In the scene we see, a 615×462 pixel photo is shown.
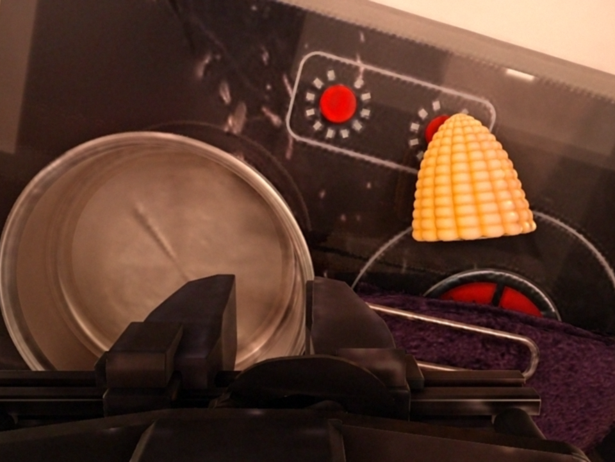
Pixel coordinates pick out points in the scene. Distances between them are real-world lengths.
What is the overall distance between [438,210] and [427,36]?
59mm

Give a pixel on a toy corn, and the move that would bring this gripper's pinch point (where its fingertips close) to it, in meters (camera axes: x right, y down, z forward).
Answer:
(467, 189), offset (0.057, -0.034, 0.018)

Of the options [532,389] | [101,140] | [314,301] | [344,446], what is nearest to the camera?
[344,446]

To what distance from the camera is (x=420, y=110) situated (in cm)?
18.7

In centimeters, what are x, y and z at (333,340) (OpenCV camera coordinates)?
(0.5, 2.0, 10.1)

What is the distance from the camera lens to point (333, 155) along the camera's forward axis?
190 mm

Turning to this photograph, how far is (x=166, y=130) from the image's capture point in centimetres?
18.8

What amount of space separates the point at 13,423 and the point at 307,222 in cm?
11.8

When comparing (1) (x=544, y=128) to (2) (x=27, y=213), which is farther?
(1) (x=544, y=128)

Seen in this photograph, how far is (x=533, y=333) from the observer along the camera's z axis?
0.600 feet

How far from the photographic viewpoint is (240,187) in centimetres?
19.2

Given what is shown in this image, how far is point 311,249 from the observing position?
0.20 meters

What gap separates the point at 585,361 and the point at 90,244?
0.17 meters

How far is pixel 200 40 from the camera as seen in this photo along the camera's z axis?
0.18 m

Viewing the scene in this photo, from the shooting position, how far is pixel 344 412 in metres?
0.09

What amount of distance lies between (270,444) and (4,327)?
171mm

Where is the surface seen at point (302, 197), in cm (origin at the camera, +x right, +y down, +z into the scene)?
(-0.2, -1.2, 19.4)

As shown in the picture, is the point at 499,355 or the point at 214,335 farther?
the point at 499,355
